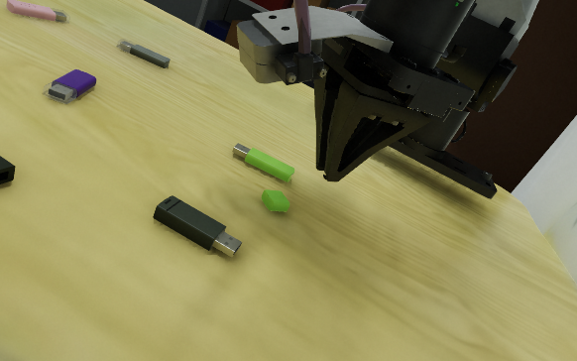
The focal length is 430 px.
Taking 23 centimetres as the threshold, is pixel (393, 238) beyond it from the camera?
yes
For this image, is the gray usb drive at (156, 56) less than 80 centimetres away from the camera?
yes
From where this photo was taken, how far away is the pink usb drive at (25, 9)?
~41.8 centimetres
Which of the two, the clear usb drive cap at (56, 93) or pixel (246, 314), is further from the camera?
the clear usb drive cap at (56, 93)
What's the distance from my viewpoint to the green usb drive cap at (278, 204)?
~30.1 centimetres
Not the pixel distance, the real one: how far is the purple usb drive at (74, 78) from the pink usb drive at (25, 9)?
~15.4 centimetres
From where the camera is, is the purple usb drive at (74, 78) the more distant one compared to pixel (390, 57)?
yes
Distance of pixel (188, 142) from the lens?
~34.0 centimetres
